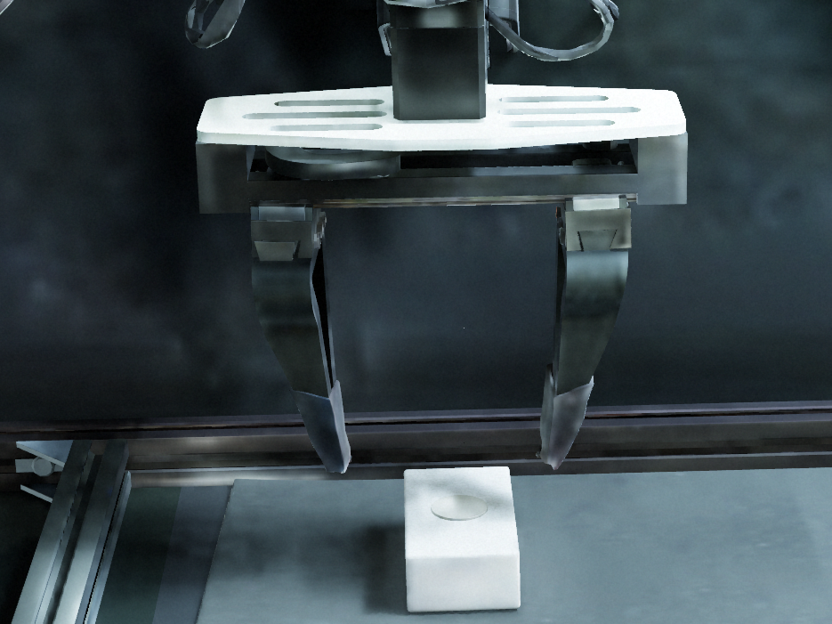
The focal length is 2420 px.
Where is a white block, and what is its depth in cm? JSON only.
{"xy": [480, 533], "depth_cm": 78.5}
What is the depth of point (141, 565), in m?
0.82
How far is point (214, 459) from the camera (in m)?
0.88
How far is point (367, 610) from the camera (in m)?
0.78
